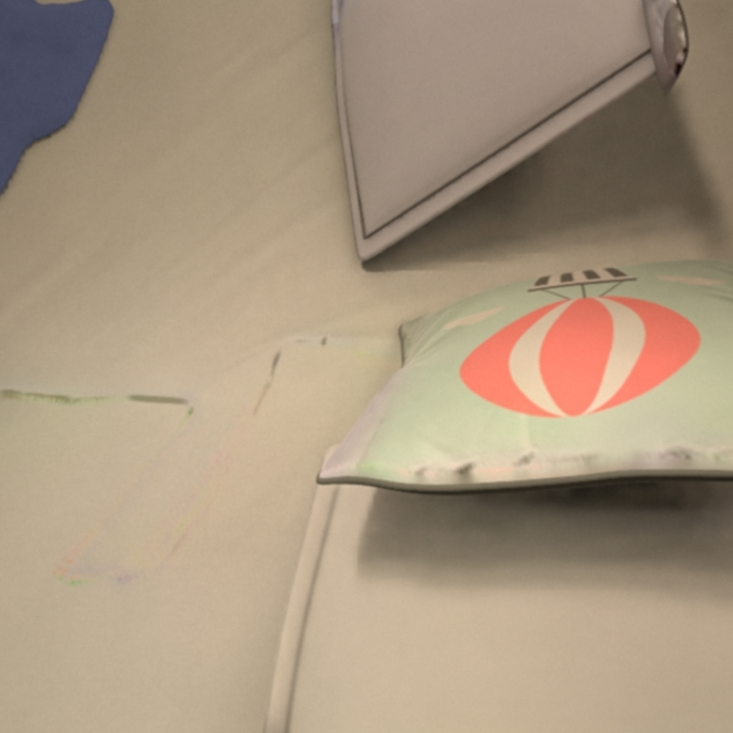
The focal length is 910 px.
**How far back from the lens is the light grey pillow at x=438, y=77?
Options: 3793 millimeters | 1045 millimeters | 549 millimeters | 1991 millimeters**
1045 millimeters

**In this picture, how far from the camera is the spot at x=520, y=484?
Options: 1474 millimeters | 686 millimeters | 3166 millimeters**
686 millimeters

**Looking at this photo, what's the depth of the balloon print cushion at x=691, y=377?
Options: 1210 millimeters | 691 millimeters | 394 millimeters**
691 millimeters

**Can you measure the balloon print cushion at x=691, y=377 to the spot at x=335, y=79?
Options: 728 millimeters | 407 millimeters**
728 millimeters

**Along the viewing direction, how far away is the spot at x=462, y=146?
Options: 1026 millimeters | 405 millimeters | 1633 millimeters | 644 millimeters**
1026 millimeters

